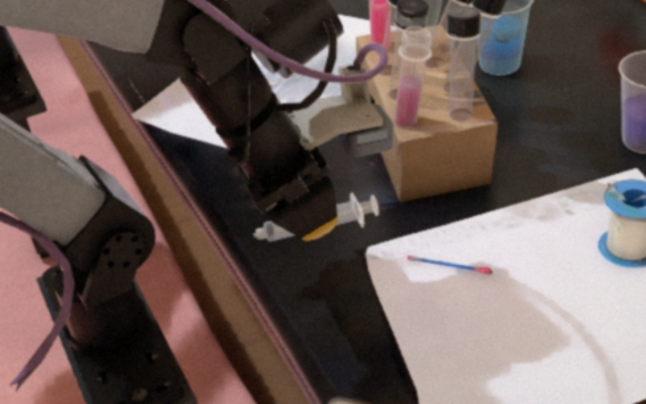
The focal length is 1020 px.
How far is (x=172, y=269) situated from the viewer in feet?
4.434

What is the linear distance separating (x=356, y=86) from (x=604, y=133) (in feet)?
1.105

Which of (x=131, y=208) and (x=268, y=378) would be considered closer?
(x=131, y=208)

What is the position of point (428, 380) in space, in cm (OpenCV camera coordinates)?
(8.5, 14.4, 82.3)

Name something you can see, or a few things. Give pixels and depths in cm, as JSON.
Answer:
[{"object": "clear plastic syringe", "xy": [354, 209], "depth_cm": 90.9}, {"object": "spool", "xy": [638, 231], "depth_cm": 88.7}, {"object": "white paper sheet", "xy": [502, 331], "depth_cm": 85.9}]

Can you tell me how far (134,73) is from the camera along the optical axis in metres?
1.237

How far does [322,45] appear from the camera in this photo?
0.805m

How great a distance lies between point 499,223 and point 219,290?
43.85 inches

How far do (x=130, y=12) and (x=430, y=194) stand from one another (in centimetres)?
41.1

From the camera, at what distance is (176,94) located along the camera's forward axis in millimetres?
1188

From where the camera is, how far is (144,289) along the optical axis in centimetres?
132.7

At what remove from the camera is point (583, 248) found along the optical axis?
930 mm

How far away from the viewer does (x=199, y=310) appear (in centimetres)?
129.7

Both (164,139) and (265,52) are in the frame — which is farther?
(164,139)

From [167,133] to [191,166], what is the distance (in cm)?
7.2

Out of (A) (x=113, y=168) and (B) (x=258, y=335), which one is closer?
(A) (x=113, y=168)

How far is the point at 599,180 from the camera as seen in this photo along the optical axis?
1.002 m

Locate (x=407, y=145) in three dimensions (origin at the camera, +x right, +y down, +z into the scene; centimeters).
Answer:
(7.9, -5.3, 96.0)
